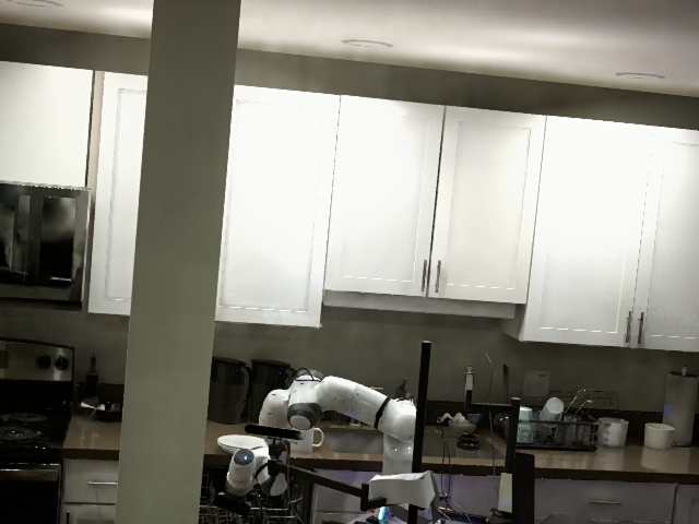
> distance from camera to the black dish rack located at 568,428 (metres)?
4.68
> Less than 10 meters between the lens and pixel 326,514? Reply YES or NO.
YES
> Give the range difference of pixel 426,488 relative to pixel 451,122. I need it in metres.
-1.22
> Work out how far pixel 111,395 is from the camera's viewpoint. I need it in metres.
4.66
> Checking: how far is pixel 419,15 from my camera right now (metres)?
3.14
